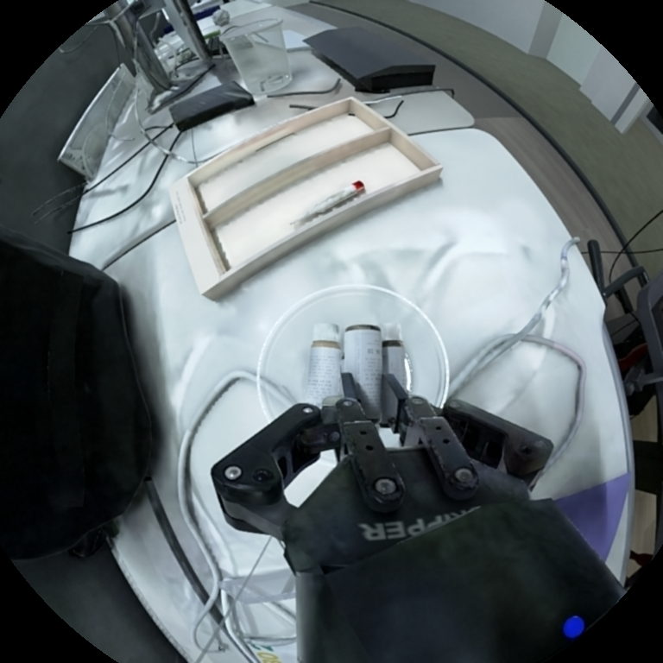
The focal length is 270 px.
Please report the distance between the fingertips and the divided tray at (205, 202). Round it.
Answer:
Approximately 31 cm.
